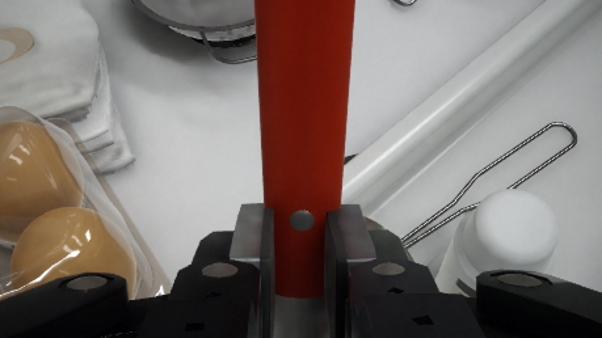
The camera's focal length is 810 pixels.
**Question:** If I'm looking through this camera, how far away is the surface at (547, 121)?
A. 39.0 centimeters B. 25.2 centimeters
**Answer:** A

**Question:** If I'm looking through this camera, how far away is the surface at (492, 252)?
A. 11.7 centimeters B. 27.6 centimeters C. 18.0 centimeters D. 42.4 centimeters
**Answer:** B

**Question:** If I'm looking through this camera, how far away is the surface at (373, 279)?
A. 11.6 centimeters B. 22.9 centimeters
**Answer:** A

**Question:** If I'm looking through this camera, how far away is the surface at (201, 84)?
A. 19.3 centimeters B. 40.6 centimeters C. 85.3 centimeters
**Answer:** B

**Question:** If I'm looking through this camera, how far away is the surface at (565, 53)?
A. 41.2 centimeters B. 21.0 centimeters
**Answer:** A

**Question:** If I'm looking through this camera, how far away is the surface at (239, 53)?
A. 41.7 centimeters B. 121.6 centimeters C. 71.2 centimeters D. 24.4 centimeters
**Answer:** A

